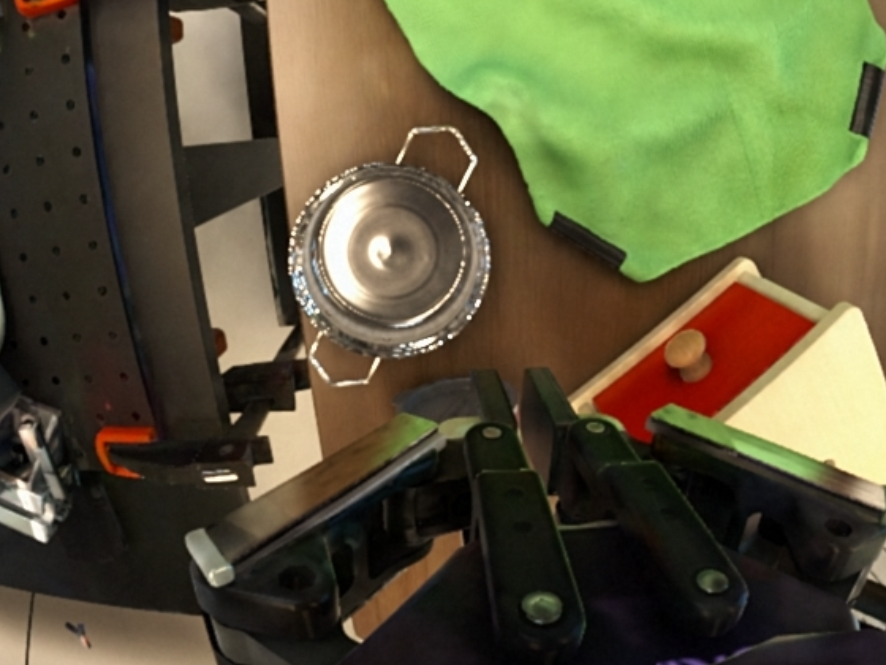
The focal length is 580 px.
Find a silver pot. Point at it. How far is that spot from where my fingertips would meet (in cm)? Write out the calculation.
Where the fingertips would meet: pixel (507, 399), depth ≈ 16.8 cm
Silver pot: pixel (348, 254), depth ≈ 31.2 cm
Ahead = object depth - fingertip depth = 31.2 - 16.8 = 14.4 cm
Right of the fingertips ≈ -5.9 cm
Down from the fingertips ≈ -5.4 cm
Distance = sqrt(ahead^2 + right^2 + down^2) = sqrt(14.4^2 + (-5.9)^2 + (-5.4)^2) = 16.5 cm
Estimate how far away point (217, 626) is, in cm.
7.8
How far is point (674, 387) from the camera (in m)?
0.273
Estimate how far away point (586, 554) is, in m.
0.085
